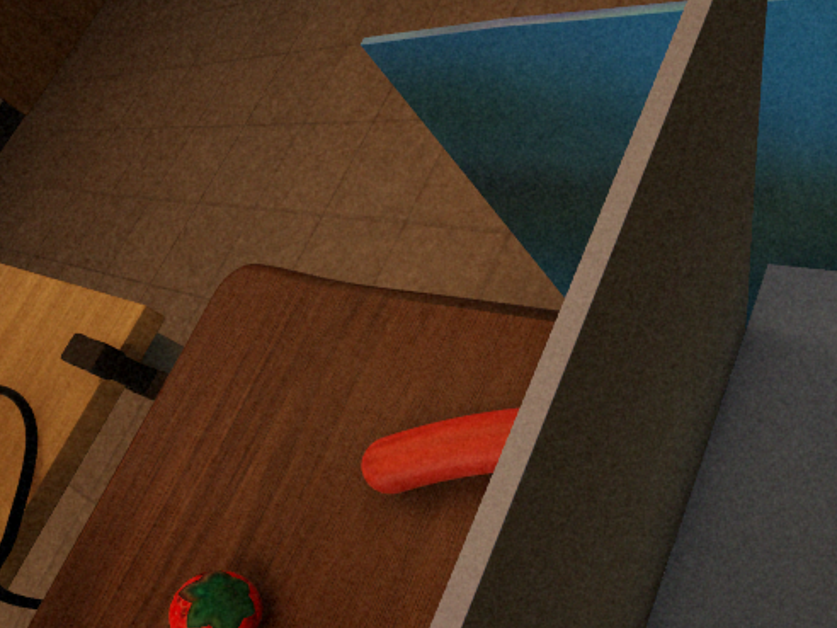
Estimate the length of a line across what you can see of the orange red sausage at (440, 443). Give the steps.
Actual size ≈ 2.5 cm
Edge pixels: (436, 422), (448, 479)
Size in the image = √((448 − 436)² + (479 − 422)²) = 58 px
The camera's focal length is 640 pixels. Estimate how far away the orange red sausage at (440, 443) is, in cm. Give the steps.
Distance = focal length × actual size / size in the image = 640 × 2.5 / 58 = 27.6 cm
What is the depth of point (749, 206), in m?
0.211
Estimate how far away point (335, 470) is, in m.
0.325
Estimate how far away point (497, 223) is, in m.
1.344
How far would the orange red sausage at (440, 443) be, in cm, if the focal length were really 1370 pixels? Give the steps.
Distance = focal length × actual size / size in the image = 1370 × 2.5 / 58 = 59.1 cm
